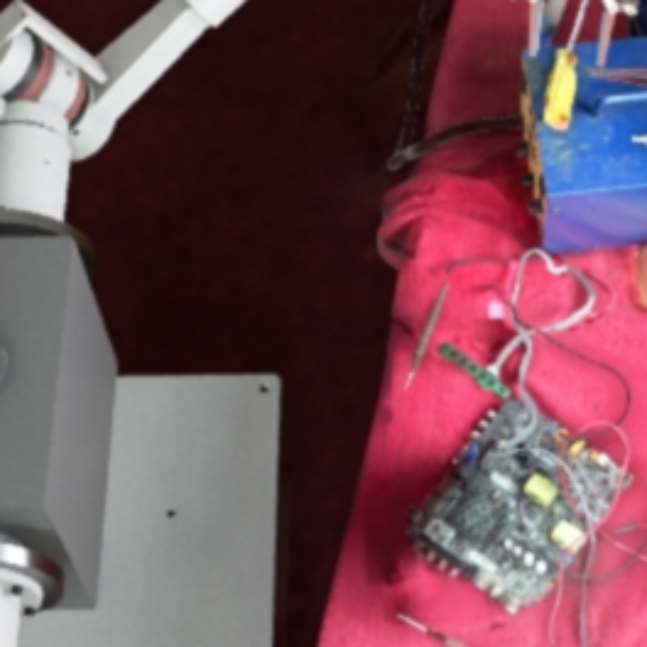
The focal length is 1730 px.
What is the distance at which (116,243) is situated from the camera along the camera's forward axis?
9.140 feet

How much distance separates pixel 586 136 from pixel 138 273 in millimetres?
1134

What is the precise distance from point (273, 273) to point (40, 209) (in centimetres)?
104.5

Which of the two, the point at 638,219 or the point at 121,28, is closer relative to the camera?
the point at 638,219

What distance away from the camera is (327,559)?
2524 millimetres

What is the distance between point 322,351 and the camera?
267.7 cm

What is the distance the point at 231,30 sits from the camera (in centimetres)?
297.0

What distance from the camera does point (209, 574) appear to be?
2.109 meters

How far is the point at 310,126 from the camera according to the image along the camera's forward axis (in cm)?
287.0

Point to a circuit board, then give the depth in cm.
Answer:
(496, 557), 172.0 cm

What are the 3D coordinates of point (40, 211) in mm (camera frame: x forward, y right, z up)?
(1719, -279, 111)

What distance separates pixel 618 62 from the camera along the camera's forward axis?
182.2 centimetres

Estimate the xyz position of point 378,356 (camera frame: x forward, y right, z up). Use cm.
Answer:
(266.8, 8.5, -5.0)

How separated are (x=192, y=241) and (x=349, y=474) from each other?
18.68 inches

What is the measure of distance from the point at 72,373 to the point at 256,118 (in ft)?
4.315

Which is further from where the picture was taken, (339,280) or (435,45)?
(435,45)

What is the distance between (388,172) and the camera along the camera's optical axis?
2820 millimetres

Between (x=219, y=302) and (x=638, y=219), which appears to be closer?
(x=638, y=219)
